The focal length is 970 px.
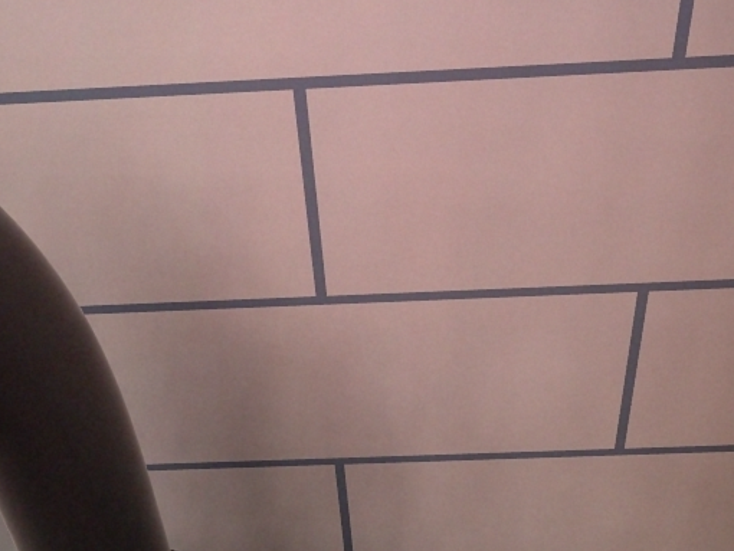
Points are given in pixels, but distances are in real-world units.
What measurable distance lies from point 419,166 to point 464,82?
0.014m

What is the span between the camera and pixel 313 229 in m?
0.142

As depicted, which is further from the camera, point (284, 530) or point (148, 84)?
point (284, 530)

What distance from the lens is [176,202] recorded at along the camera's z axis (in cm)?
13.9

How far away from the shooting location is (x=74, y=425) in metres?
0.118

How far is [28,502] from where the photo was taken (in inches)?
4.84

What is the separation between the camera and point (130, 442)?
0.130 meters

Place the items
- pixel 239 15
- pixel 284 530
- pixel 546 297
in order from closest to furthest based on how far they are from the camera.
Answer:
pixel 239 15 < pixel 546 297 < pixel 284 530

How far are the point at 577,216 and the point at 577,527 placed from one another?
72mm

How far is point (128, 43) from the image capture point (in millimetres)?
124

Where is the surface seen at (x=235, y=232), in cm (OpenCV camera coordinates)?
(-1.9, -0.6, 14.3)

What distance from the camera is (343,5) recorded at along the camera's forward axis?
12.1 cm

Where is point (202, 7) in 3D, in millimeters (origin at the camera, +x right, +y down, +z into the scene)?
(-21, -34, 121)

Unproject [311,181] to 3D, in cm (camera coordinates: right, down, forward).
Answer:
(-0.8, -1.3, 13.7)

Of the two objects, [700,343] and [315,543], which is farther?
[315,543]

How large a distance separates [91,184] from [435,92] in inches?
1.99

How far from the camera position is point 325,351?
0.157m

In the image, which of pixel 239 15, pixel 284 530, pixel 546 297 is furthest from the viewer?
pixel 284 530

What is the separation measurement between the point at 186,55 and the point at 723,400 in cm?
10.5

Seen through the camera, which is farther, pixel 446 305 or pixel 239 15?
pixel 446 305

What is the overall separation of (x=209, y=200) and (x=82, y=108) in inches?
0.85

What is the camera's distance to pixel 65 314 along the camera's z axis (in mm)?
112
